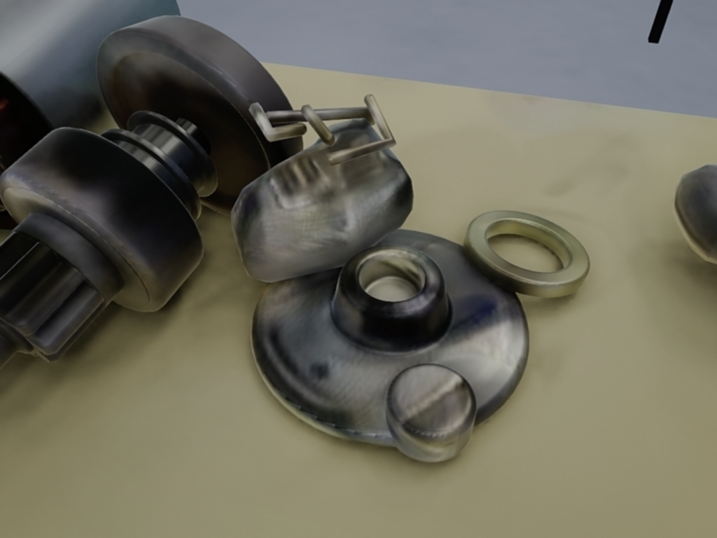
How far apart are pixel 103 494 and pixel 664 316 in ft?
0.482

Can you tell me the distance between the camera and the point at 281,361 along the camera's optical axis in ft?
0.494

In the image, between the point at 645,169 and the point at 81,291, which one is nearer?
the point at 81,291

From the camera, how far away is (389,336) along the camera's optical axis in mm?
148

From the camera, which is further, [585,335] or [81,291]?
[585,335]

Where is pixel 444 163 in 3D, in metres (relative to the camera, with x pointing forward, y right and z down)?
(0.221, 0.031, -0.037)

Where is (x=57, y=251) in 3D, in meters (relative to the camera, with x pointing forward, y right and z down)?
(0.137, -0.066, -0.004)

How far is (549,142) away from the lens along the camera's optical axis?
0.759 ft

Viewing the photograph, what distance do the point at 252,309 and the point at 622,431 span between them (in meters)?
0.098

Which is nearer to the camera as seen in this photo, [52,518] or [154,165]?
[52,518]

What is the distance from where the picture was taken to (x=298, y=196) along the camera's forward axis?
0.149 metres

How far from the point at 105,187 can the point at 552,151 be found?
0.158 meters

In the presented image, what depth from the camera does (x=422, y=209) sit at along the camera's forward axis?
203mm

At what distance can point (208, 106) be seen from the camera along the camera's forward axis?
0.163 meters

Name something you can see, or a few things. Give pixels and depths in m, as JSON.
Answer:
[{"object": "round metal plate", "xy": [422, 365], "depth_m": 0.142}, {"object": "metal ring", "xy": [511, 274], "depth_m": 0.165}]

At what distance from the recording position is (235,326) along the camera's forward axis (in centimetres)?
16.7

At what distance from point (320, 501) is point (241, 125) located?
0.094 m

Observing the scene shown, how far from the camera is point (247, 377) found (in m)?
0.155
